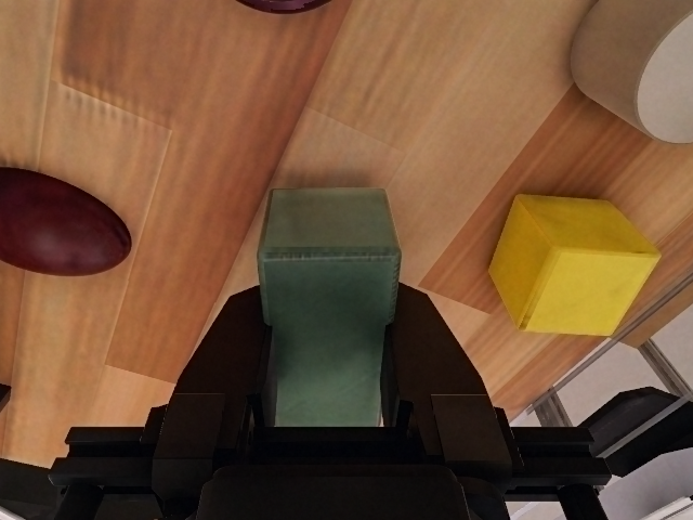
1. Say the depth of pixel (417,241). (in meters) A rough figure will do.
around 0.15 m
2. distance the dark red egg seen at (31,205) and the yellow block seen at (572,274)
(in meters) A rough figure will do.
around 0.14 m
3. What depth would a depth sensor at the camera report for the yellow block seen at (572,274), in meters? A rough figure will do.
around 0.12 m
4. Can you tell if pixel (23,31) is closer to the camera than pixel (616,323)?
yes
5. From the camera's point of view, is pixel (144,286) or pixel (377,238) farther away?
pixel (144,286)
